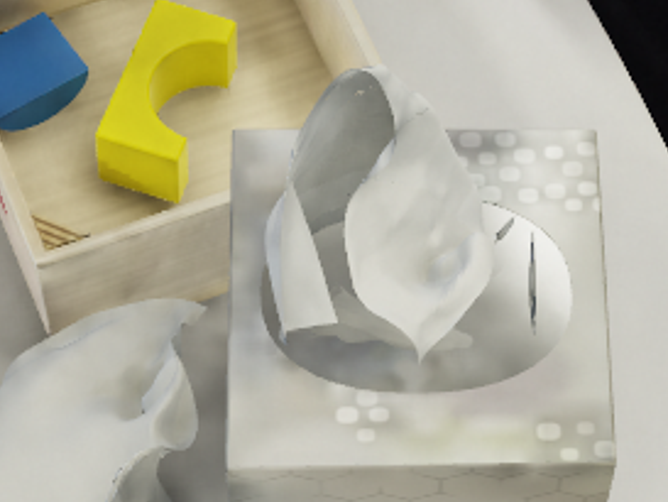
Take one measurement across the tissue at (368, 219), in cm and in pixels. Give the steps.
Actual span ≈ 6.5 cm
Opposite edges: (286, 184), (491, 273)
Span in the image = √((491 − 286)² + (273 − 184)²) = 223 px
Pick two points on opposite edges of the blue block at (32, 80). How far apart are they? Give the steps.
Actual span ≈ 3.4 cm
Opposite edges: (6, 31), (52, 117)
Span in the image = √((52 − 6)² + (117 − 31)²) = 98 px
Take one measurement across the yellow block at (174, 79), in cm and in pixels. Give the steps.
Actual span ≈ 6.7 cm
Opposite edges: (129, 188), (203, 12)
Span in the image = √((203 − 129)² + (188 − 12)²) = 191 px
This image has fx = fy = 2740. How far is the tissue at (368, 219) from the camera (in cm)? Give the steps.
Depth = focal length × actual span ÷ span in the image = 2740 × 6.5 ÷ 223 = 79.9 cm
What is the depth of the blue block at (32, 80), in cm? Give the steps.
Depth = focal length × actual span ÷ span in the image = 2740 × 3.4 ÷ 98 = 95.1 cm
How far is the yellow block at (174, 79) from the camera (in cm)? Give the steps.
Depth = focal length × actual span ÷ span in the image = 2740 × 6.7 ÷ 191 = 96.1 cm
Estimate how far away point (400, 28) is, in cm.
100.5
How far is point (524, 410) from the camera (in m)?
0.791
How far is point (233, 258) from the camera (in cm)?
80.6
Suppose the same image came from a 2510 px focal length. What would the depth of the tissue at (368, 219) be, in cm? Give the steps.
Depth = focal length × actual span ÷ span in the image = 2510 × 6.5 ÷ 223 = 73.2 cm
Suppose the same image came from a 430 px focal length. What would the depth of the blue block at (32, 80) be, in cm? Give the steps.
Depth = focal length × actual span ÷ span in the image = 430 × 3.4 ÷ 98 = 14.9 cm
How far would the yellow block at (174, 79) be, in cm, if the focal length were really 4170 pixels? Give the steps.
Depth = focal length × actual span ÷ span in the image = 4170 × 6.7 ÷ 191 = 146.3 cm
